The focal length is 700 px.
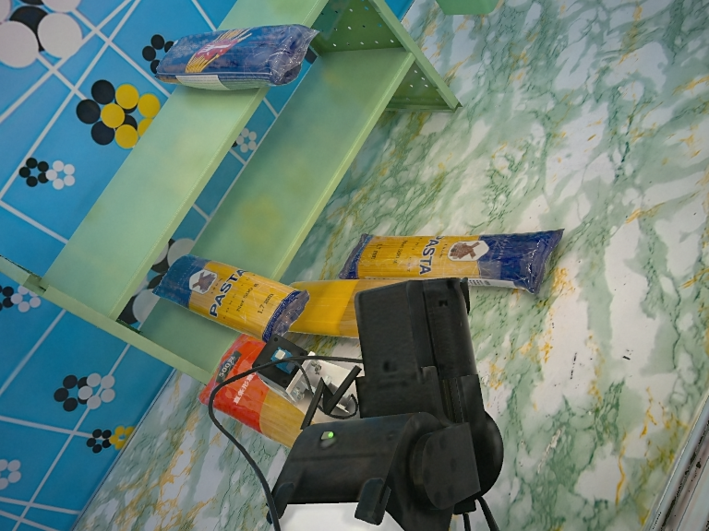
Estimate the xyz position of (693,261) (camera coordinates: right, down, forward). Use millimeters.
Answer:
(324, -4, 665)

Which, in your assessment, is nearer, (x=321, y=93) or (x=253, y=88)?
(x=253, y=88)

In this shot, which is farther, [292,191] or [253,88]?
[292,191]

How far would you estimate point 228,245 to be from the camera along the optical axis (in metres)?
0.92

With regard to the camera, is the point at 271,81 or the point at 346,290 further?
the point at 346,290

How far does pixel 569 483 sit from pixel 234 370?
1.088ft

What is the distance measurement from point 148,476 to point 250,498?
0.21 metres

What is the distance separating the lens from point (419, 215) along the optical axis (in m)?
0.92

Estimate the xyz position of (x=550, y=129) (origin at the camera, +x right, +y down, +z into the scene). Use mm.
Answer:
(243, -169, 865)

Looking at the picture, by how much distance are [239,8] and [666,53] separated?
53.4cm

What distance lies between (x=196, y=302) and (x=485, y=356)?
1.147 feet

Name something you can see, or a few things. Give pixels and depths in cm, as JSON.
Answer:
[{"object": "blue pasta bag", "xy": [283, 44], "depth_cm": 69.9}]

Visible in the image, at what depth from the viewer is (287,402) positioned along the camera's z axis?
0.63 metres

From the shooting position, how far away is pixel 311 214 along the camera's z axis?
84.9 cm

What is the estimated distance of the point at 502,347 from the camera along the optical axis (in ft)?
2.43

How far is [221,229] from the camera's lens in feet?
3.14

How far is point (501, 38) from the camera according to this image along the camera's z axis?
1.02 metres

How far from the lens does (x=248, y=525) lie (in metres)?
0.82
